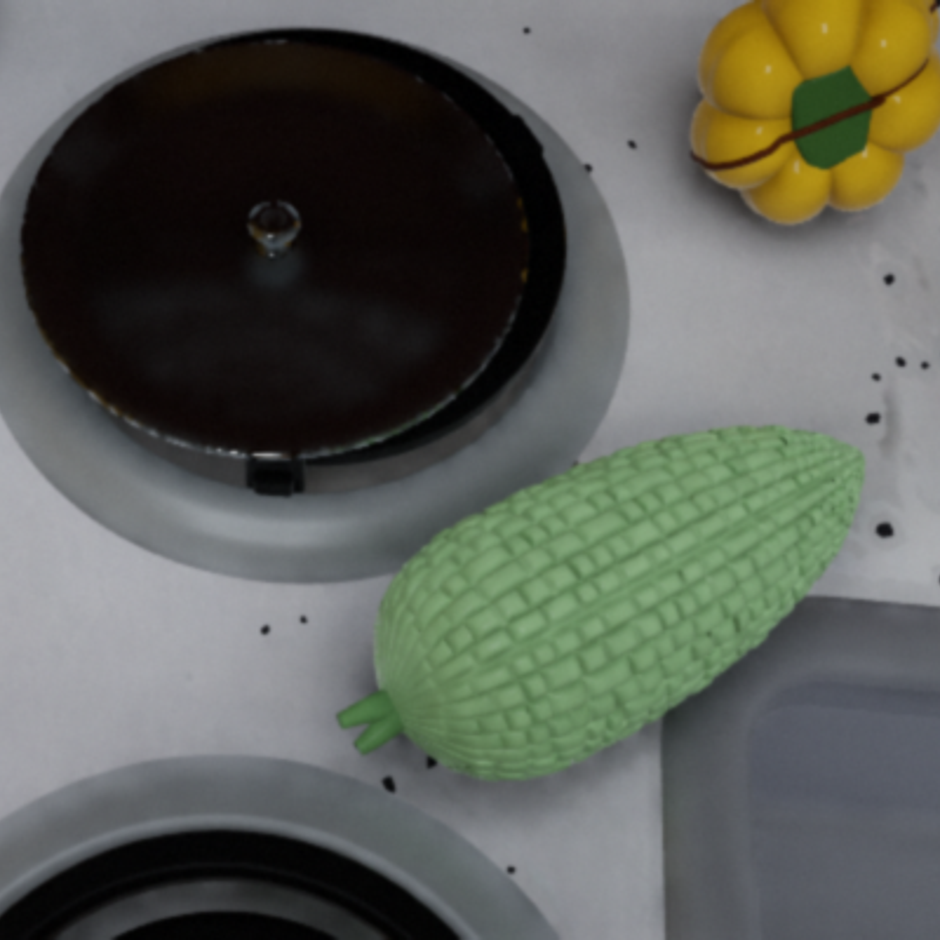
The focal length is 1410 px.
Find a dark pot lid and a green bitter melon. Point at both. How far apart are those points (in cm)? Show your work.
Dark pot lid: pixel (224, 313), depth ≈ 25.3 cm
Green bitter melon: pixel (541, 689), depth ≈ 20.4 cm
Gap across the image ≈ 7.7 cm
Depth gap = 25.3 − 20.4 = 4.9 cm
Straight-line distance = √(gap across the image² + depth gap²) = √(7.7² + 4.9²) = 9.1 cm
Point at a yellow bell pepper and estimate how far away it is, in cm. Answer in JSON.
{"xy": [802, 85], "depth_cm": 25.8}
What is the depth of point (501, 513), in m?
0.220
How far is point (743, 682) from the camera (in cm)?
24.2
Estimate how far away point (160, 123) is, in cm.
27.3
